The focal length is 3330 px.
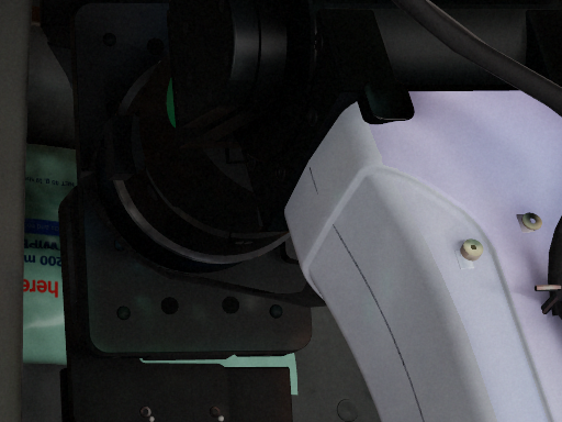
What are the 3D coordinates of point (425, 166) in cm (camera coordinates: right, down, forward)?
(3.2, -1.0, 74.9)

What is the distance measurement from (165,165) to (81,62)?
84 millimetres

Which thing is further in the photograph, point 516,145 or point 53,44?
point 53,44

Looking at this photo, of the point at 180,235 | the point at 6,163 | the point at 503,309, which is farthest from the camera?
the point at 180,235

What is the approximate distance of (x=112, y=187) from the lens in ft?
3.046

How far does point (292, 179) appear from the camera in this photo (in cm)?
78.0

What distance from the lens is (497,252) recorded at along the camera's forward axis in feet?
2.431

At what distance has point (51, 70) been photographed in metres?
1.118

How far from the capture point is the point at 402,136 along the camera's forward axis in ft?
2.468

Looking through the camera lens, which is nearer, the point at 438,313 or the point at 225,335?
the point at 438,313

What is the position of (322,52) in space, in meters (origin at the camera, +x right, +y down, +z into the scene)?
(0.009, -0.036, 0.765)

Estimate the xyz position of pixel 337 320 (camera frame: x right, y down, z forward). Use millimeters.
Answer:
(13, 25, 776)

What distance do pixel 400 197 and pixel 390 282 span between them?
20 mm

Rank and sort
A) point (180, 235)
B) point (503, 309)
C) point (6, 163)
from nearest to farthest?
point (503, 309) → point (6, 163) → point (180, 235)

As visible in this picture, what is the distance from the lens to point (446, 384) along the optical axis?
734 millimetres

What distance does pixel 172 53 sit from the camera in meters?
0.825

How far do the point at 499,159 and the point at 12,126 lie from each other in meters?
0.136

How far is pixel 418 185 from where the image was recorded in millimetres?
747

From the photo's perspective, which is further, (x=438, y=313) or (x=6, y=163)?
(x=6, y=163)

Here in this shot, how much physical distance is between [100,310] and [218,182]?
98mm

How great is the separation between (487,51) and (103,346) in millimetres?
236

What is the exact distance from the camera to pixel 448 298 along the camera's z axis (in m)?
0.735

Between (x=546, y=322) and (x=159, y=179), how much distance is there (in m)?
0.179
